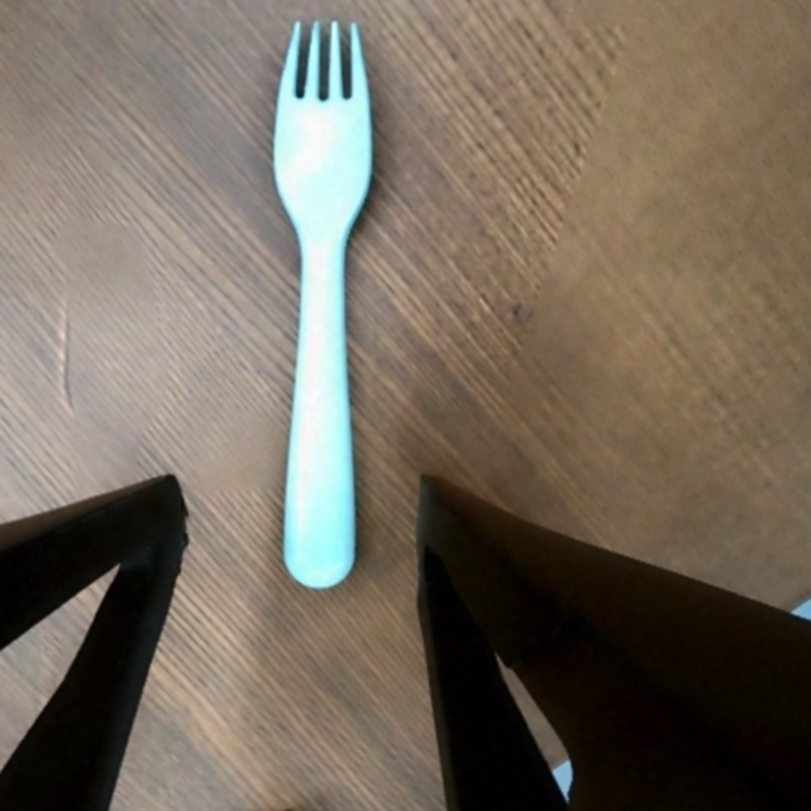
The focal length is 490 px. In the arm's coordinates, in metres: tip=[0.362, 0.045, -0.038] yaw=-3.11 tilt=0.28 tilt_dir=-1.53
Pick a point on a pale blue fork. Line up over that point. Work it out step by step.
Pale blue fork: at (309, 183)
Where the gripper would land: (315, 451)
Gap right in the picture ≈ -0.001 m
Gap up in the picture ≈ 0.072 m
Picture right, in the arm's axes = (cos(yaw), sin(yaw)) = (cos(-3.11), sin(-3.11)) = (-1.000, -0.032)
Picture up, in the arm's axes = (-sin(yaw), cos(yaw)) = (0.032, -1.000)
Move = gap right × picture right + gap up × picture up = -0.001 × (-1.000, -0.032) + 0.072 × (0.032, -1.000) = (0.003, -0.072) m
Target = tip + move = (0.362, 0.045) + (0.003, -0.072) = (0.365, -0.027) m
Distance to move = √(0.003² + (-0.072)²) = 0.072 m
Lined up before the move (within 0.02 m)? 0.072 ≥ 0.02, so no
